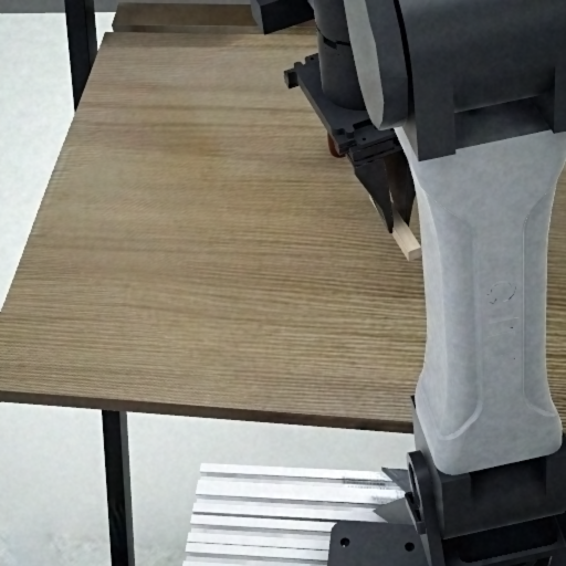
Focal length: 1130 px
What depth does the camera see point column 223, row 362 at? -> 32.3in
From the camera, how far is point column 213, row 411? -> 31.6in
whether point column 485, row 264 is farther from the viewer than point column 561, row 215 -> Nope
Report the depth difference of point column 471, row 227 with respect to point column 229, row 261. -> -16.4in
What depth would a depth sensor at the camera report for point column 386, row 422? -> 30.6in
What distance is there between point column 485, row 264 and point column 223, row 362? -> 14.7in
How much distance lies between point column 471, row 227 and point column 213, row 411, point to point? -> 14.9in
